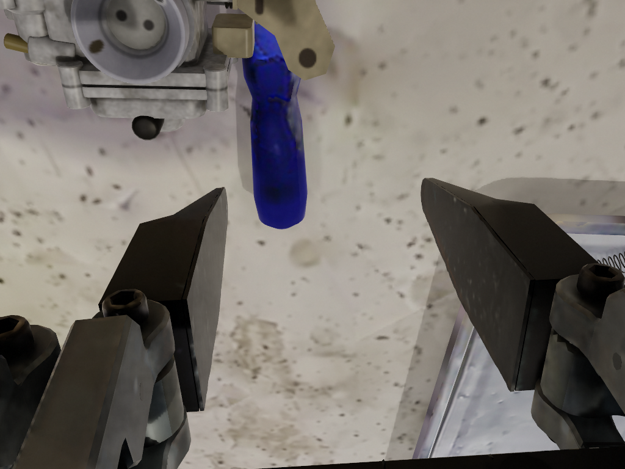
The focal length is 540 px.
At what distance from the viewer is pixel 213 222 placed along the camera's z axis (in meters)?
0.106

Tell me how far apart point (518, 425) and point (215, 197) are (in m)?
0.385

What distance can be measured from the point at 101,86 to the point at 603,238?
280 mm

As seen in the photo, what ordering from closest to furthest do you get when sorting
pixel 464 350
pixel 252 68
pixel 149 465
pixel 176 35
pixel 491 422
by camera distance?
pixel 149 465
pixel 176 35
pixel 252 68
pixel 464 350
pixel 491 422

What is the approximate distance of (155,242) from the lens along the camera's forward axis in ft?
0.294

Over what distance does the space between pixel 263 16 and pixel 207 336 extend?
4.78 inches

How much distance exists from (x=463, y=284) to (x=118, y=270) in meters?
0.063

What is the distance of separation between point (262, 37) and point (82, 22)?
2.96 inches

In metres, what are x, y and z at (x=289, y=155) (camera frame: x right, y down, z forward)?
(-0.011, -0.036, 0.248)

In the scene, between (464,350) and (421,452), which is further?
(421,452)

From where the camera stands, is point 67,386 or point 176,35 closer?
point 67,386

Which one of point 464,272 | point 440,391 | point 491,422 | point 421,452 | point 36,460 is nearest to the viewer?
point 36,460

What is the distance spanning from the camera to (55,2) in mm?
170

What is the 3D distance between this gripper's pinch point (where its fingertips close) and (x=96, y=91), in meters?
0.095

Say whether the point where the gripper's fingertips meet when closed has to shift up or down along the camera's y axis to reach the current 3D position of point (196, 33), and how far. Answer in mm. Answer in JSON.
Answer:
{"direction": "up", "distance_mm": 57}

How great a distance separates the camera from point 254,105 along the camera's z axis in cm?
24.1

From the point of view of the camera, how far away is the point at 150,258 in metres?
0.085

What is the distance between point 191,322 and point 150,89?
12.6cm

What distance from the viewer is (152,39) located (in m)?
0.177

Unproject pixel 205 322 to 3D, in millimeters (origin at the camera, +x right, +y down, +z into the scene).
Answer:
(-18, 14, 89)

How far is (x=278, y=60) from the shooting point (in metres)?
0.223

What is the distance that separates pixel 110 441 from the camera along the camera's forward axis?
0.145 feet

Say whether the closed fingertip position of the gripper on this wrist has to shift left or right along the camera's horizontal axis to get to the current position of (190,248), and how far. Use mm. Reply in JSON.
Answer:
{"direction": "left", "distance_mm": 23}

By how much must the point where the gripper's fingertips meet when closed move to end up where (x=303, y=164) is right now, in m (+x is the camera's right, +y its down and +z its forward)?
(-0.007, -0.023, 0.125)

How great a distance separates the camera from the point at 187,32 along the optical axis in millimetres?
169

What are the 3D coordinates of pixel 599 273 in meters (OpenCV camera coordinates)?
(0.037, 0.005, 0.071)

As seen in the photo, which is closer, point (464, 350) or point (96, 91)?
point (96, 91)
